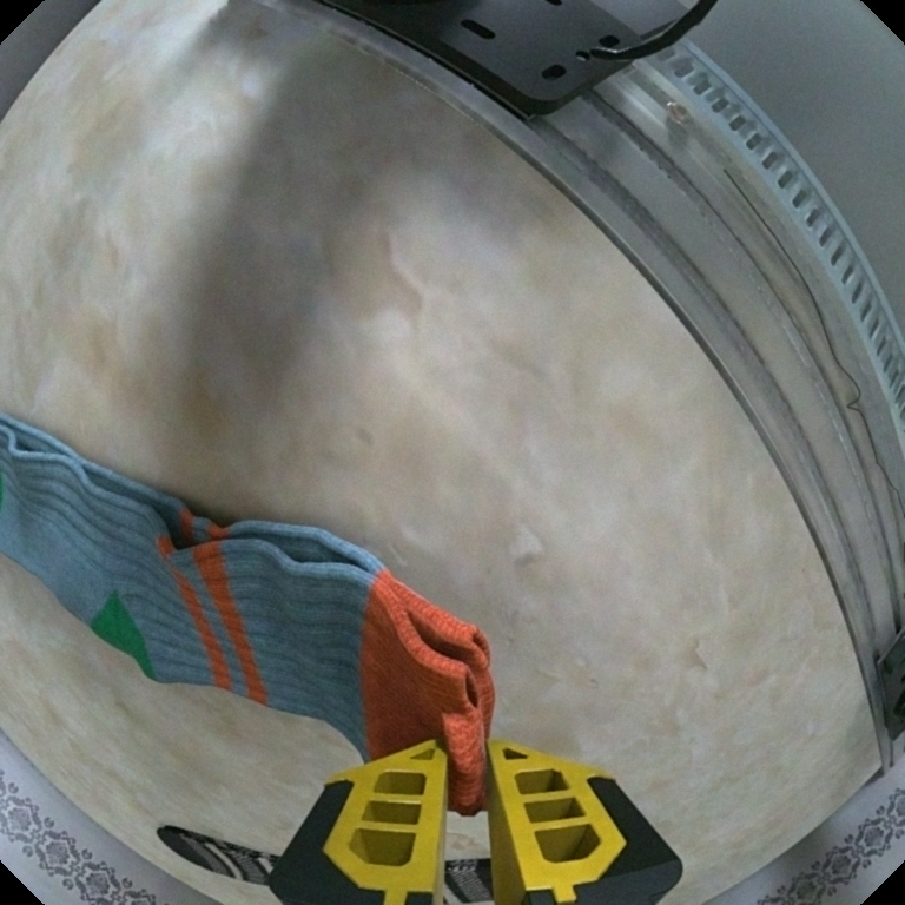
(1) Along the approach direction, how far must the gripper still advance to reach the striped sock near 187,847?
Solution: 5.1 centimetres.
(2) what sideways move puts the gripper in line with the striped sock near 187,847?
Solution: 23.7 centimetres to the left.
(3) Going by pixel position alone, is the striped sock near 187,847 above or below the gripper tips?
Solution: Below.
